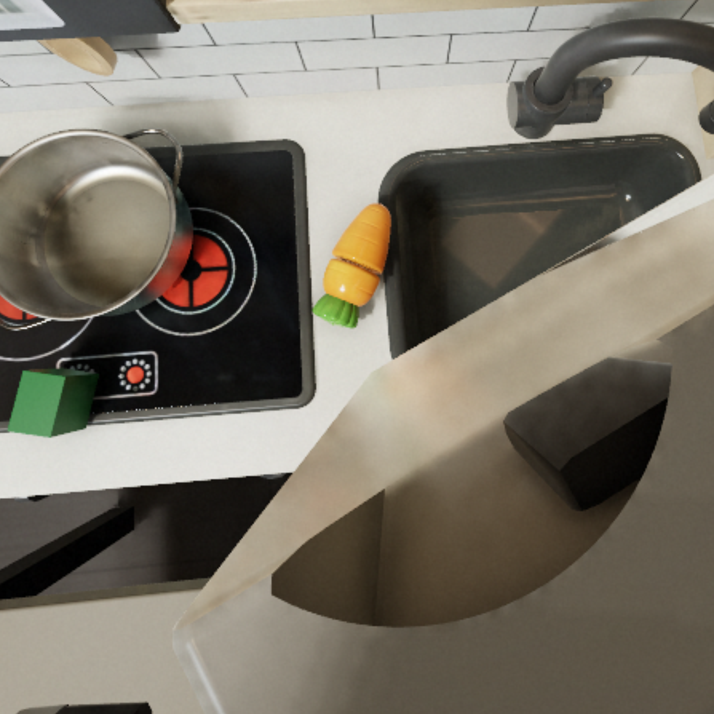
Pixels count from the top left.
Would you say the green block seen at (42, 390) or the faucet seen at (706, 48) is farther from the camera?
The green block.
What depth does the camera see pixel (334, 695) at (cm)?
1.7 cm.
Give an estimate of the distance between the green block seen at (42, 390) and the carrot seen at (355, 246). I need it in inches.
8.2 in.
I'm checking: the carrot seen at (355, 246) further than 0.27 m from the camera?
Yes.
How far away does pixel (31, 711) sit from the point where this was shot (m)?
0.082 m.
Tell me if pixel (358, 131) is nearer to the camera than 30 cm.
No.
